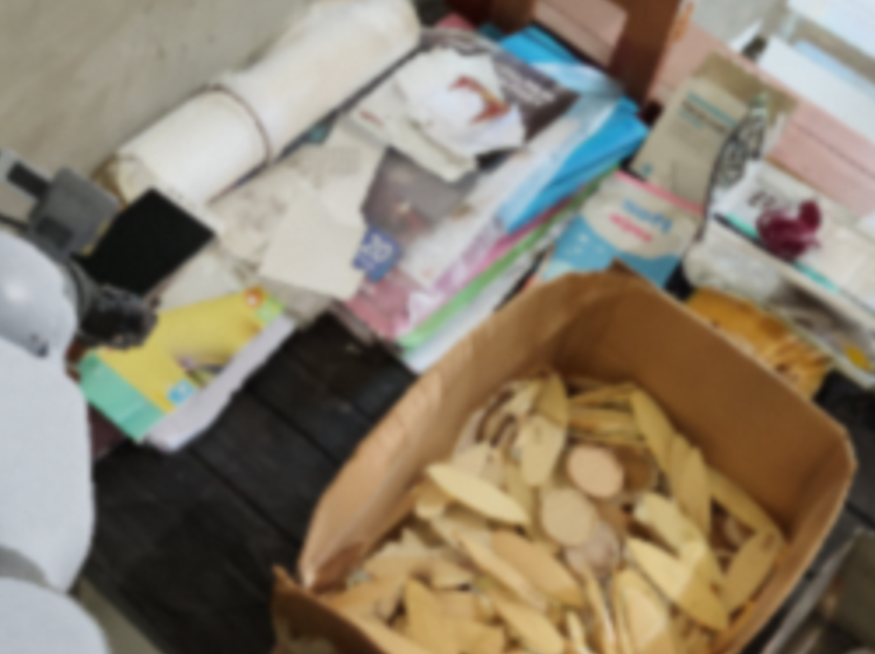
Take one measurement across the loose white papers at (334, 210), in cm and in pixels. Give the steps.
Real span ~ 7.6 cm
Opposite edges: (297, 192), (367, 227)
Span in the image = sqrt((367 - 297)**2 + (227 - 192)**2) = 78 px
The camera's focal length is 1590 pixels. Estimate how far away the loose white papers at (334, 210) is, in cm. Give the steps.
Depth = focal length * real span / span in the image = 1590 * 7.6 / 78 = 154.9 cm
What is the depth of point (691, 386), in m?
1.283
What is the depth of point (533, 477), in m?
1.277
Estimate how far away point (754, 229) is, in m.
1.459
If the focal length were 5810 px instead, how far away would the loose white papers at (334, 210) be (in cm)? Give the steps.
Depth = focal length * real span / span in the image = 5810 * 7.6 / 78 = 566.1 cm
